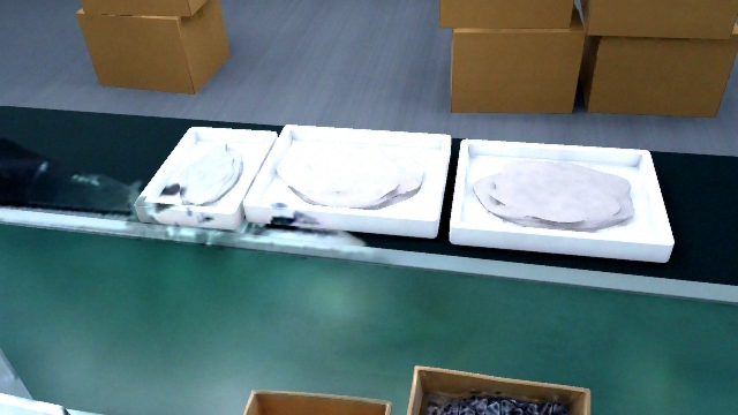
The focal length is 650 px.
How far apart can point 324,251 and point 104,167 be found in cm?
60.4

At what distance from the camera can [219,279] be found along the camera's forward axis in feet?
3.856

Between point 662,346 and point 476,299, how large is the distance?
0.976ft

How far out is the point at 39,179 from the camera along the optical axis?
1443 millimetres

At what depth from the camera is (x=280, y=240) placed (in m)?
1.241

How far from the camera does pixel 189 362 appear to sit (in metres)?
1.030

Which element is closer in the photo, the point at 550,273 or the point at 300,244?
the point at 550,273

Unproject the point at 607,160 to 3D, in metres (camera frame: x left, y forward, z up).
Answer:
(-0.501, 1.360, 0.098)

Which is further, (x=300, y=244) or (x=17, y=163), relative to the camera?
(x=17, y=163)

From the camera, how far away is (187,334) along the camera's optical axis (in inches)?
42.35

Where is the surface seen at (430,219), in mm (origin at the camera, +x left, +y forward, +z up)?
(-114, 1199, -22)

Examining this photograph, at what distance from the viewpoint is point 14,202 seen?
137.9 centimetres

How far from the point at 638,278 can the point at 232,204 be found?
75.9cm

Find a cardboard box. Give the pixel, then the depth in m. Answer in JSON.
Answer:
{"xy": [466, 382], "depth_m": 0.831}

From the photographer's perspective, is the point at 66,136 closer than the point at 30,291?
No

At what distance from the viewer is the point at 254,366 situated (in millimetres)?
1019

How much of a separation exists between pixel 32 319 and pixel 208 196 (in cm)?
38.6

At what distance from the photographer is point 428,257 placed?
3.887 ft
